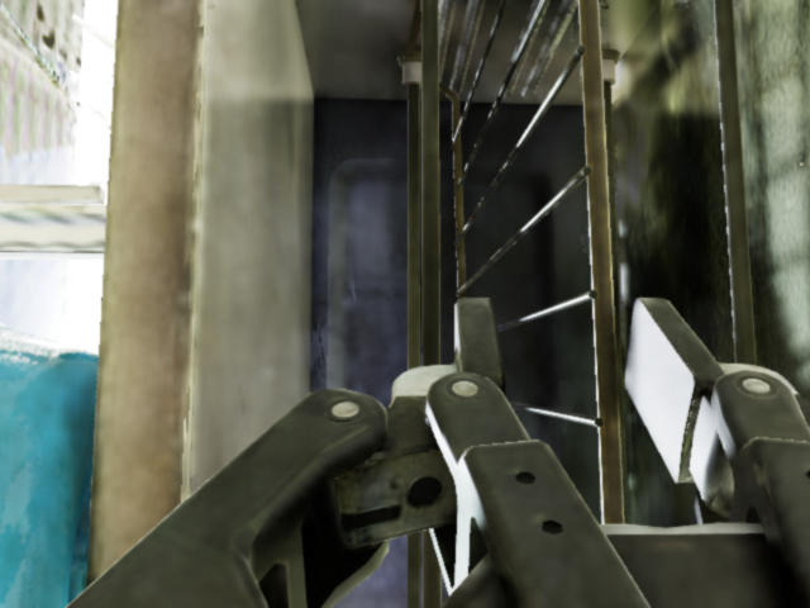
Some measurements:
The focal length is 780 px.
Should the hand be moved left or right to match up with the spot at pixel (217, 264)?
Left
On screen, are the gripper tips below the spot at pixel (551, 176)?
Yes
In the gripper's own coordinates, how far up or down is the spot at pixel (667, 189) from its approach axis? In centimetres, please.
Down 1.6 centimetres
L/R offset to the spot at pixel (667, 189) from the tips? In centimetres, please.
Right 8.4 centimetres
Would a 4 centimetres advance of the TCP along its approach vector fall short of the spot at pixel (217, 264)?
No
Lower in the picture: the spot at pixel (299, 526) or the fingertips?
The spot at pixel (299, 526)
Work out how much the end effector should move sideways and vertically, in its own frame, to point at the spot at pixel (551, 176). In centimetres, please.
Right 5.0 centimetres and down 3.6 centimetres
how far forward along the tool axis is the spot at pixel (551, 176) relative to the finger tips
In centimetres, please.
Approximately 29.6 centimetres
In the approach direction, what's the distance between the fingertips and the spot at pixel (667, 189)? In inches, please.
Approximately 7.4 inches
